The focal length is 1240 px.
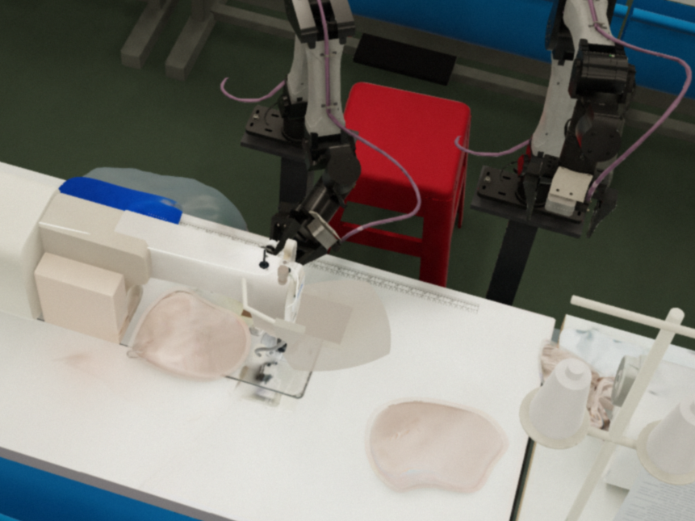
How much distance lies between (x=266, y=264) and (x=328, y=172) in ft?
0.630

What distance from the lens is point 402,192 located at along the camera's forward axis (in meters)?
2.787

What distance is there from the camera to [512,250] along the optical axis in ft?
8.029

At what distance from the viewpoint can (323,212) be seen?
2.097 m

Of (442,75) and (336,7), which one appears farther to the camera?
(442,75)

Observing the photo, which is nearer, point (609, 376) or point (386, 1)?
point (609, 376)

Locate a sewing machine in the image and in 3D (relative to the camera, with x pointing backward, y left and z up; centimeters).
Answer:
(57, 266), at (-202.4, 47.9, -1.1)

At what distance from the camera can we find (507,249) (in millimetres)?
2448

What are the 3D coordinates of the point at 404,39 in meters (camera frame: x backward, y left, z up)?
(-3.381, -0.154, 0.603)

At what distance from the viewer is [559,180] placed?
72.86 inches

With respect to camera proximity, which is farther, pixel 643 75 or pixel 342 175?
pixel 643 75

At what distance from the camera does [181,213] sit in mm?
2289

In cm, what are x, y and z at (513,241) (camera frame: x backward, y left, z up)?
(-242.3, -32.3, 3.8)

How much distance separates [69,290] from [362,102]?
1.087 metres

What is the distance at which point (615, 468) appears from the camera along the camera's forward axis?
1.937m

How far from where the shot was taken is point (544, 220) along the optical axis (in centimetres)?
233.0

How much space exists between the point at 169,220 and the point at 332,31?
49.9cm

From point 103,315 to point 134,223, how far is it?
17.2 cm
